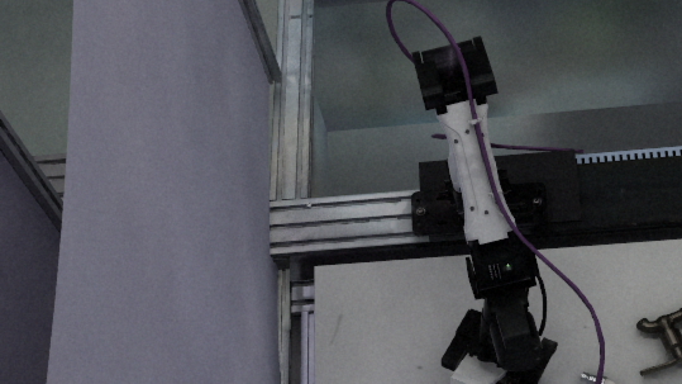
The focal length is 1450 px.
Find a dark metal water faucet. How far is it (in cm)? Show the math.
Position in the image: (661, 323)
Endpoints: (664, 315), (680, 363)
Span in pixels = √((680 − 664)² + (363 − 315)²) = 51 px
Physical span ≈ 7.1 cm
Depth = focal length × physical span ÷ span in pixels = 1450 × 7.1 ÷ 51 = 201.9 cm
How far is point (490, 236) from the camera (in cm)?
179.0
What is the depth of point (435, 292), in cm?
210.0
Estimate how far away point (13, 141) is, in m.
1.759
